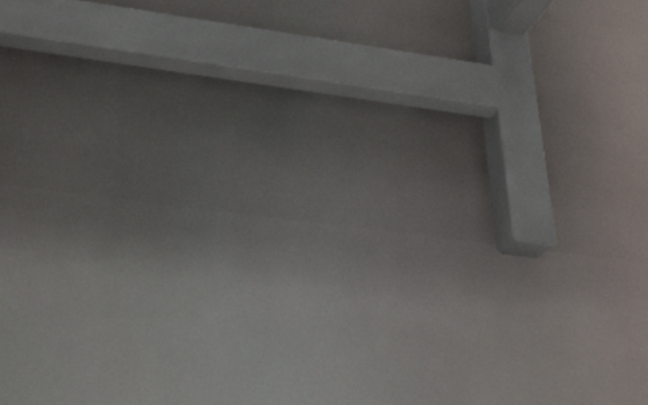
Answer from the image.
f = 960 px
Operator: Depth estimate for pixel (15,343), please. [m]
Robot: Pixel (15,343) sits about 0.770m away.
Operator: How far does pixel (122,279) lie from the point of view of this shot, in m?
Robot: Approximately 0.821m.
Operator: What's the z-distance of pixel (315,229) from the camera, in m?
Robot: The depth is 0.899m.
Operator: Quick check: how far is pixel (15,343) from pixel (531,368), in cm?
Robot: Around 46.4cm, point to point.
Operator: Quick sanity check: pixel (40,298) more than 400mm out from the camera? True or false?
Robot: True
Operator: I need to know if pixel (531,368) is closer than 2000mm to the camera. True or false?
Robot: True
